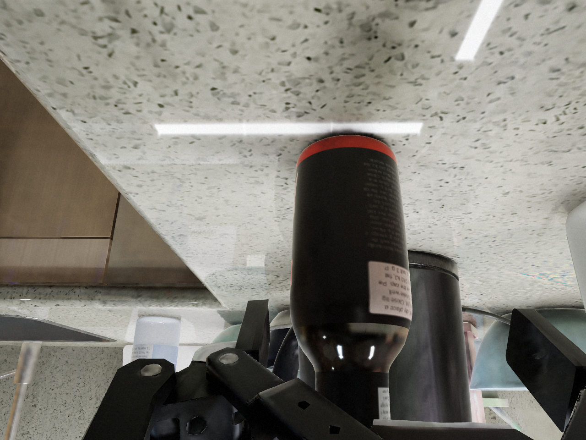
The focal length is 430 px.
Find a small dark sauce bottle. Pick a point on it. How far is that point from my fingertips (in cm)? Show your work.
Where the fingertips would meet: at (381, 311), depth ≈ 16.9 cm
Small dark sauce bottle: at (357, 356), depth ≈ 16.4 cm
Forward = object depth − fingertip depth = 16.4 − 16.9 = -0.5 cm
Right of the fingertips ≈ -1.0 cm
Down from the fingertips ≈ 1.6 cm
Straight-line distance = √(forward² + right² + down²) = √((-0.5)² + (-1.0)² + 1.6²) = 2.0 cm
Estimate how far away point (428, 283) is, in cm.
34.7
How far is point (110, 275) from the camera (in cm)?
65.7
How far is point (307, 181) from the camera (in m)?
0.19
